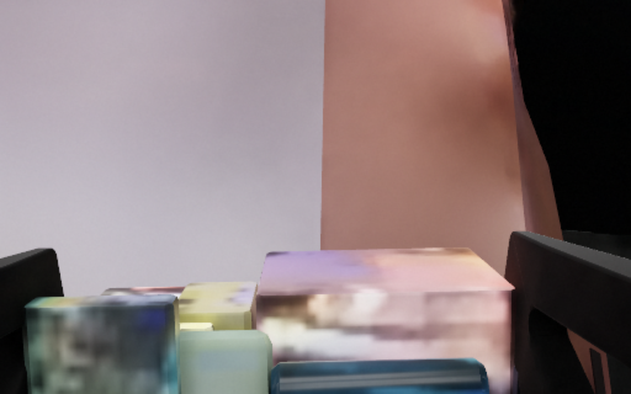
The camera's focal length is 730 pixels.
What's the z-distance of the spot at 131,180 from the camera?
A. 29 centimetres B. 56 centimetres
A.

I need the actual distance from the spot at 131,180 to the spot at 206,80, not the on-screen one.
A. 6 centimetres B. 8 centimetres
A.

Depth estimate for the spot at 391,323, please.
A. 7 centimetres B. 11 centimetres C. 4 centimetres
B.

distance camera the spot at 541,97
A. 59 centimetres B. 133 centimetres C. 89 centimetres
B.

Distance of the spot at 473,33 from camera < 17 centimetres?
A. No B. Yes
A.

How far is the spot at 391,323 located from the spot at 399,46?
A. 42 centimetres B. 113 centimetres C. 25 centimetres D. 69 centimetres
C.

What distance separates the spot at 120,81 from the camera?
A. 50 centimetres B. 31 centimetres
B.

Distance from the spot at 473,33 to the spot at 120,81?
A. 30 centimetres B. 17 centimetres C. 10 centimetres
B.

